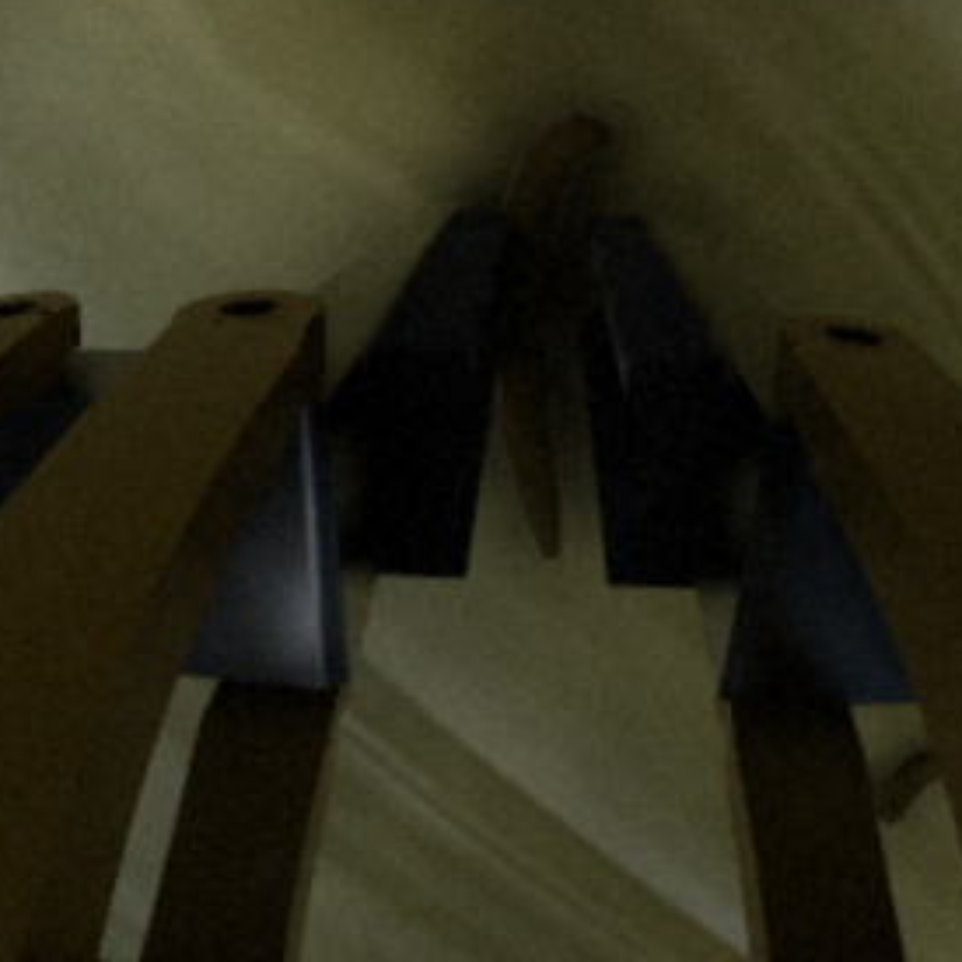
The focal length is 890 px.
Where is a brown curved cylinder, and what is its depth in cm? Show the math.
Position in the image: (540, 194)
Edges: (517, 501), (563, 119)
Size in the image = sqrt((563 - 517)^2 + (501 - 119)^2) = 385 px
Physical size ≈ 5.7 cm
Distance = focal length * physical size / size in the image = 890 * 5.7 / 385 = 13.2 cm
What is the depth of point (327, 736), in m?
0.058
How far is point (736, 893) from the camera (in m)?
0.173
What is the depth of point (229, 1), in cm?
12.4
